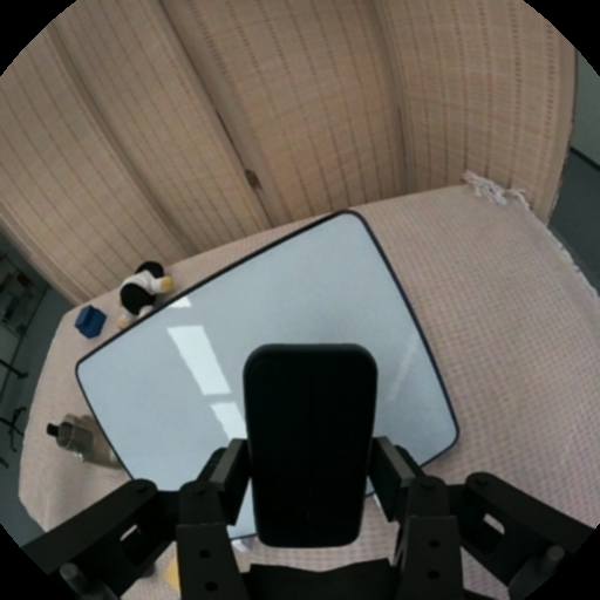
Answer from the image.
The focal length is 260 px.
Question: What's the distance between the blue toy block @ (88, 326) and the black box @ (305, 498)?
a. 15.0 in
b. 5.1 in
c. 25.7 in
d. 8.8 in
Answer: c.

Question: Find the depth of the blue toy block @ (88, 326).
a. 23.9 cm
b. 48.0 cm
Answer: b.

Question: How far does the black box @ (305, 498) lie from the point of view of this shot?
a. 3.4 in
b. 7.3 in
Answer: a.

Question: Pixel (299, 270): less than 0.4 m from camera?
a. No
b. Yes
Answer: b.

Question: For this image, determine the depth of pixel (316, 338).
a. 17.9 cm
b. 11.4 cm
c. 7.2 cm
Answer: a.

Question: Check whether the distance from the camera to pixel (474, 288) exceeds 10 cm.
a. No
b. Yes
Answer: b.

